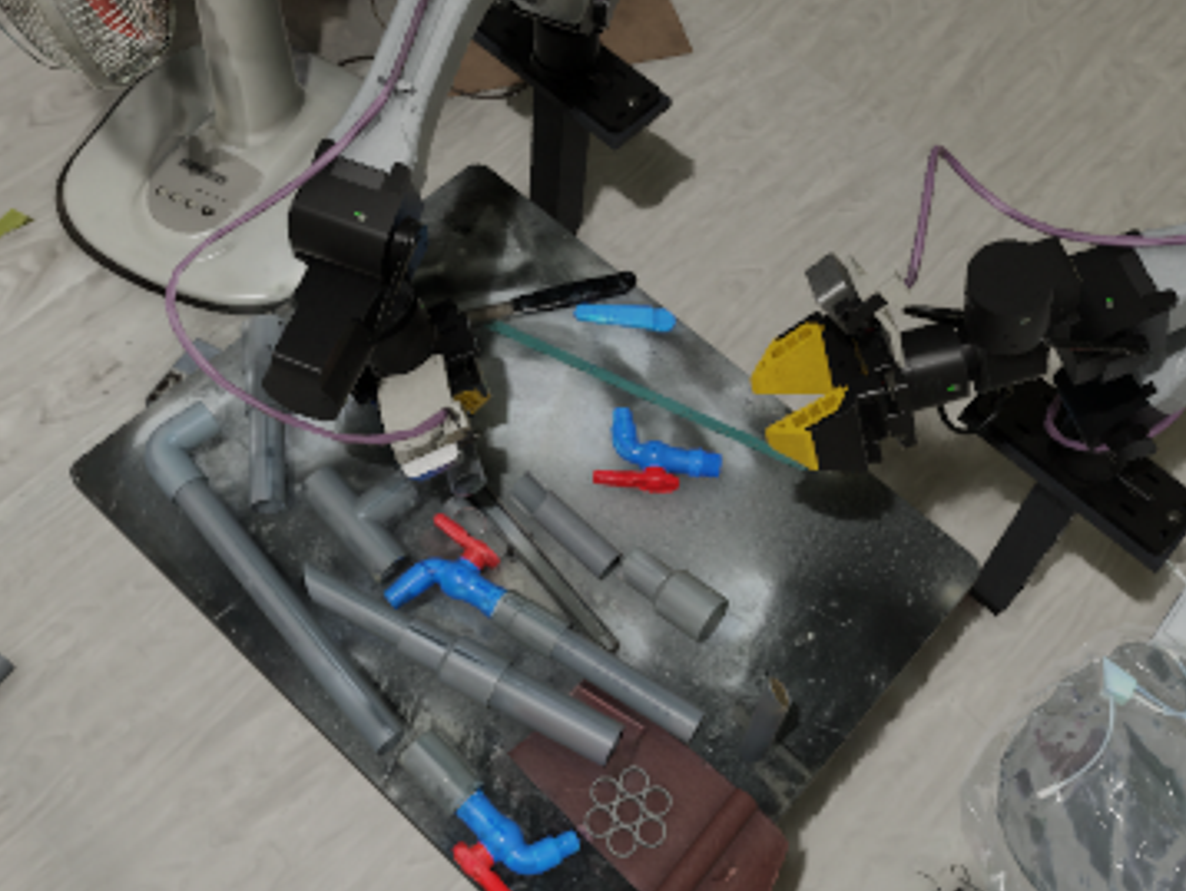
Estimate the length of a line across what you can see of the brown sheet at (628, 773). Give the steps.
Actual size ~ 9.6 cm
Opposite edges: (576, 826), (668, 734)
Apparent size = sqrt((668 - 576)**2 + (826 - 734)**2) = 130 px
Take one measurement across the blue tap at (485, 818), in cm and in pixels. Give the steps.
Actual size ~ 13.2 cm
Opposite edges: (411, 743), (541, 874)
Apparent size = sqrt((541 - 411)**2 + (874 - 743)**2) = 185 px
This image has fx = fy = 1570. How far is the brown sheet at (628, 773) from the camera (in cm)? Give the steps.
Depth = focal length * actual size / apparent size = 1570 * 9.6 / 130 = 115.9 cm
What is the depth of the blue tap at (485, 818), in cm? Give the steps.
Depth = focal length * actual size / apparent size = 1570 * 13.2 / 185 = 112.0 cm
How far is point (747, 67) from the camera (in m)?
1.955
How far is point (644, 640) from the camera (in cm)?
124.0
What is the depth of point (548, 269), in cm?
142.1
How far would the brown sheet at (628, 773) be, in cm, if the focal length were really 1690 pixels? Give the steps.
Depth = focal length * actual size / apparent size = 1690 * 9.6 / 130 = 124.8 cm
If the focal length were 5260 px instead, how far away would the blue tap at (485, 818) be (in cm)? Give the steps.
Depth = focal length * actual size / apparent size = 5260 * 13.2 / 185 = 375.3 cm
